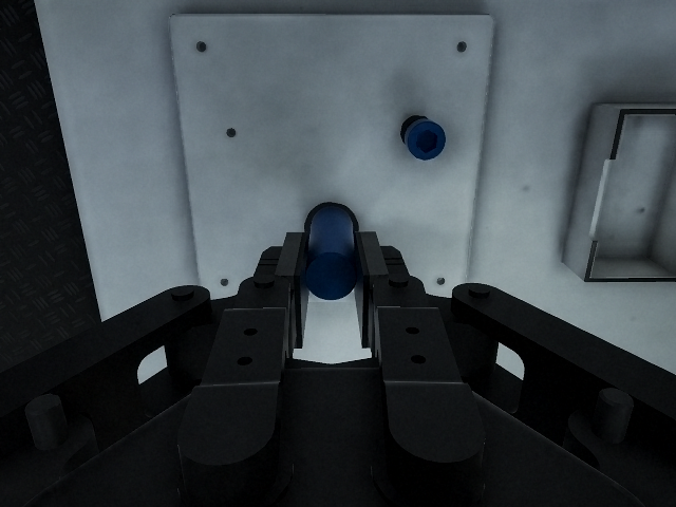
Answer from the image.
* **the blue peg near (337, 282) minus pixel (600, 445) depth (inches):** 2.7
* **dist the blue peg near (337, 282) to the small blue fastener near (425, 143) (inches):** 2.3
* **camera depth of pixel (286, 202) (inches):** 7.4
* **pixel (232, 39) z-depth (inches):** 6.5
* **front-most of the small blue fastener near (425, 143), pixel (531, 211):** small blue fastener near (425, 143)
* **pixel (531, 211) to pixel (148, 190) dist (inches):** 6.2
